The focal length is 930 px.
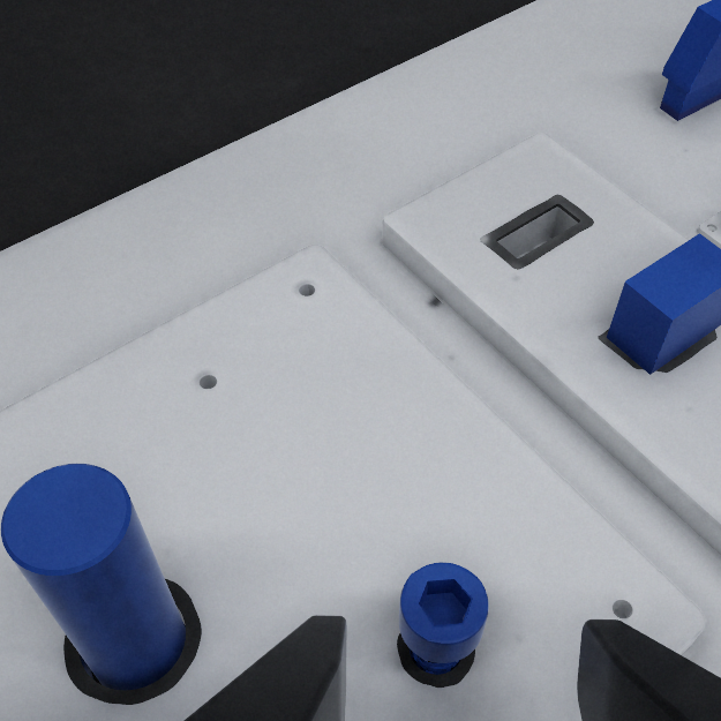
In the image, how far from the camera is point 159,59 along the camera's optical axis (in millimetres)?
275

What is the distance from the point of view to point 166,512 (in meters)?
0.163

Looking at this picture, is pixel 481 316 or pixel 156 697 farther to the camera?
pixel 481 316

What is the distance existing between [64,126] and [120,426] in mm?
116

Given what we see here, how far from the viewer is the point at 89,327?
0.660ft

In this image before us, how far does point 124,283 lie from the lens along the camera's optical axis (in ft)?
0.686

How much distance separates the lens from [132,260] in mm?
213

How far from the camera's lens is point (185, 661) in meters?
0.146

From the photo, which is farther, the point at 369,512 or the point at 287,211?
the point at 287,211

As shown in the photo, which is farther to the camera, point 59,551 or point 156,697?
point 156,697

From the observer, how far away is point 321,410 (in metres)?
0.176

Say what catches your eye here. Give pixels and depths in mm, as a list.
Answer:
- small blue cylinder (452, 592): 138 mm
- blue angular peg (695, 58): 231 mm
- blue block (698, 297): 172 mm

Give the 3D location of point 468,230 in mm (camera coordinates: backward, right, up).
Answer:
(-207, 24, 29)

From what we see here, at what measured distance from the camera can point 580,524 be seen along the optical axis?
161 millimetres

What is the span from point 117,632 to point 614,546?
84 mm

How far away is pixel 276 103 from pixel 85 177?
0.056 metres

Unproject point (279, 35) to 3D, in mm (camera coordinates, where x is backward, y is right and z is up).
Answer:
(-282, -24, 96)

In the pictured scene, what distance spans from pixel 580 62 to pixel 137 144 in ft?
0.400
